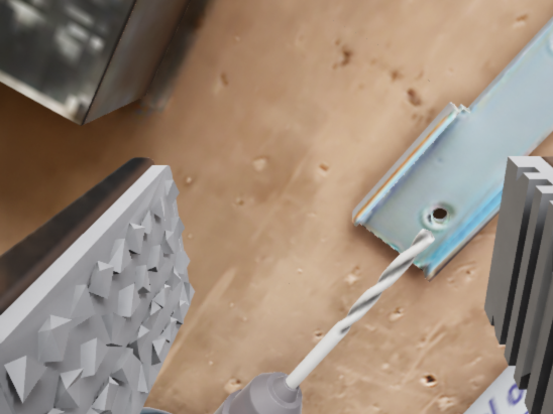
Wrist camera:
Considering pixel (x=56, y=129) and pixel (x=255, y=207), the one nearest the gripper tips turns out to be pixel (x=255, y=207).
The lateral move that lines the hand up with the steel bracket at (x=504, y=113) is 0.054 m to the right.
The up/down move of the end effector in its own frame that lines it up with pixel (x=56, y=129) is 0.018 m down.
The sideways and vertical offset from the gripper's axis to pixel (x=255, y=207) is 0.033 m to the left and 0.048 m down.
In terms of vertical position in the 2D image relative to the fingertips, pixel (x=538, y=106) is further up.
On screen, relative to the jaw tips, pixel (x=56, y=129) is higher.
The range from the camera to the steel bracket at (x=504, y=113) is 0.165 m.
